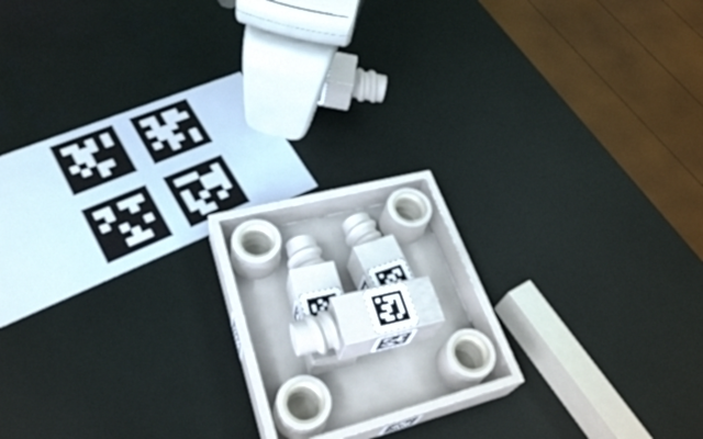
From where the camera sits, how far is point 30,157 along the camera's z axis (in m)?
0.47

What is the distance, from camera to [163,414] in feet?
1.32

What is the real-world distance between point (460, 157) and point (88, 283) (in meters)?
0.29

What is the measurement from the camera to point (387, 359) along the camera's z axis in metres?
0.43

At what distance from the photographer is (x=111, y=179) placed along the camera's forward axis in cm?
47.6

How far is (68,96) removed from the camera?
1.662 ft

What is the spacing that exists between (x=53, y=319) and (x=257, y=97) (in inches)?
7.62

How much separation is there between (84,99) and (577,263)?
0.40m

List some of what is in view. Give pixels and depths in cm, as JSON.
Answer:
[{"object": "white threaded block", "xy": [352, 323], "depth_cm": 37.7}]

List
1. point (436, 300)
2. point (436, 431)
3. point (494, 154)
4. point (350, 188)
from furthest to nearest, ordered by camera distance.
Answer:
point (494, 154) → point (350, 188) → point (436, 431) → point (436, 300)

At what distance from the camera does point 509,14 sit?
1730 mm

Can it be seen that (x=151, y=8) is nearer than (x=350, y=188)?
No

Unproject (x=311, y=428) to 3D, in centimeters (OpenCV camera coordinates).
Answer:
(-2.3, 12.0, 37.9)

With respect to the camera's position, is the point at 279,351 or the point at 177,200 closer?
the point at 279,351

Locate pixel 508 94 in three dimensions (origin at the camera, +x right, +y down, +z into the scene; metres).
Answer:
(0.136, -0.109, 0.577)

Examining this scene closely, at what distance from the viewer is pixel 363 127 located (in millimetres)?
534

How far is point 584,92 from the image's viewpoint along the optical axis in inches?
64.14

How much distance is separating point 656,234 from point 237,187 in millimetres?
330
